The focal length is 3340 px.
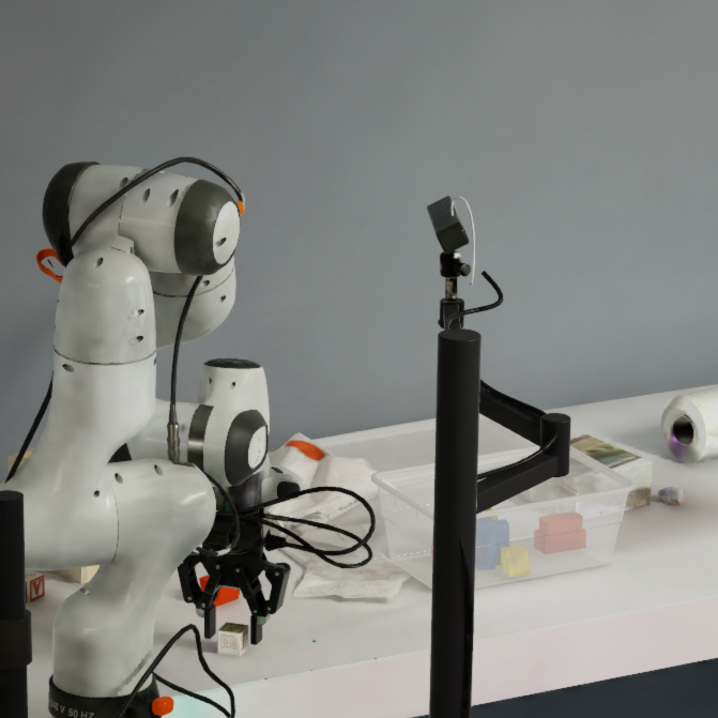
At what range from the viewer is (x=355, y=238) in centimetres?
479.7

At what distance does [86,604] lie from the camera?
144.53 inches

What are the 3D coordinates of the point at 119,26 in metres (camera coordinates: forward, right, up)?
(4.535, -0.324, 0.450)

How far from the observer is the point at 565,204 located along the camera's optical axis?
494.9 cm

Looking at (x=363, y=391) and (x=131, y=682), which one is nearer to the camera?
(x=131, y=682)

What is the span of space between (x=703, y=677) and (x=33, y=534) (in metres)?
1.969

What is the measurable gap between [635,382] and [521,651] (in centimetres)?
100.0

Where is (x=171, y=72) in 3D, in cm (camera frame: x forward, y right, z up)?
(459.0, -25.7, 39.3)

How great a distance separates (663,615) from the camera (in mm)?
4266

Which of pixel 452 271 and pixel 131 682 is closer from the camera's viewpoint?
pixel 131 682

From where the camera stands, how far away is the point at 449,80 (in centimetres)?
480.0

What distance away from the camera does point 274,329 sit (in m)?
4.775

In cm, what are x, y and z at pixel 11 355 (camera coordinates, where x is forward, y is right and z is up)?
(459.3, -47.6, 0.4)

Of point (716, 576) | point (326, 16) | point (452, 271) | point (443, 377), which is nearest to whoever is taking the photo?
point (443, 377)

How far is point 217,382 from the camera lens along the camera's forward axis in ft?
12.938

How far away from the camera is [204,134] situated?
15.222 feet

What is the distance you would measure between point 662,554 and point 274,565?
0.643 m

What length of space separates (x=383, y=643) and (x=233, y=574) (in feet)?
0.708

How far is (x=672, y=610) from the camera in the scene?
4270 mm

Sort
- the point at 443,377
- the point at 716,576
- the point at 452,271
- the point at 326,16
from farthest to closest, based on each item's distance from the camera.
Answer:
the point at 326,16
the point at 716,576
the point at 452,271
the point at 443,377

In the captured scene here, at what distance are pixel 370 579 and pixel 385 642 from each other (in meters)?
0.199

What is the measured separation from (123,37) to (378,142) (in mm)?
434
